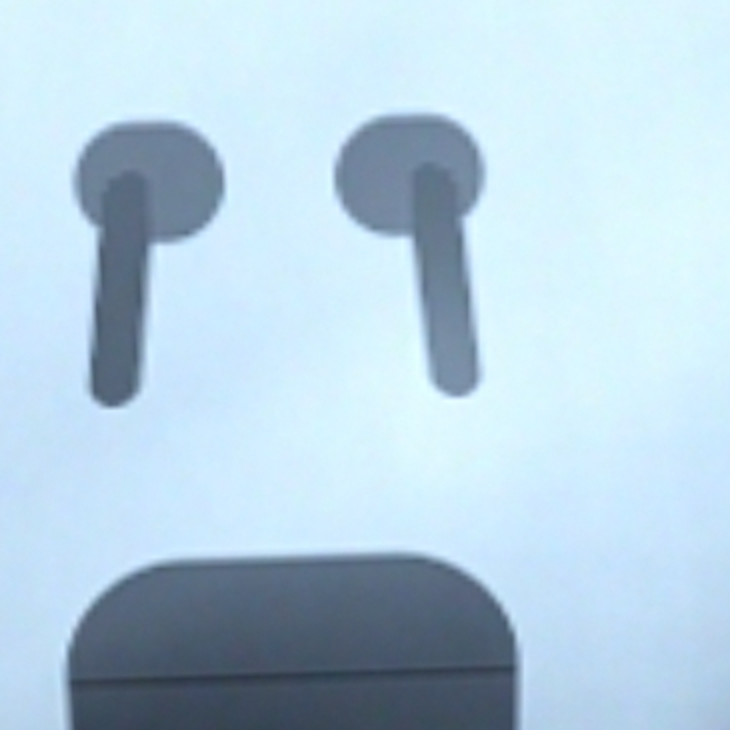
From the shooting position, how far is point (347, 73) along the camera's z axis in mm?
91

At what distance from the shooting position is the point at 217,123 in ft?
0.299

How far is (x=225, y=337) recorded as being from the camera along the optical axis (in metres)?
0.096

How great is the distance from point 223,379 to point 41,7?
0.099 feet

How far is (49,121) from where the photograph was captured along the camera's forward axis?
9.0 centimetres

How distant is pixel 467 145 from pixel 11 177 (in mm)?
33

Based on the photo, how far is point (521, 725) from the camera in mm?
107

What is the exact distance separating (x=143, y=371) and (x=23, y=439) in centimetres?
1.1

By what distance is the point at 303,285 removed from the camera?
95 millimetres

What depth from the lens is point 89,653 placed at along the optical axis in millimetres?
102

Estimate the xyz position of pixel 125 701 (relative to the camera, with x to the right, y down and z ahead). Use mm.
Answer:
(-19, 27, 104)

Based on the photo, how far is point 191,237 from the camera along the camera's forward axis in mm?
93

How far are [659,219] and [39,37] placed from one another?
0.047m

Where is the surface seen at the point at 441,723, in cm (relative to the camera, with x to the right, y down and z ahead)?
(0.6, 2.9, 10.6)

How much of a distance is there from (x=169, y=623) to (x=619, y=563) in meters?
0.036

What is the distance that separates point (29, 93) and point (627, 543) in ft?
0.187

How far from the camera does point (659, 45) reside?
9.2cm

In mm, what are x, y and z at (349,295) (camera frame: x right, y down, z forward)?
(-1, -5, 96)
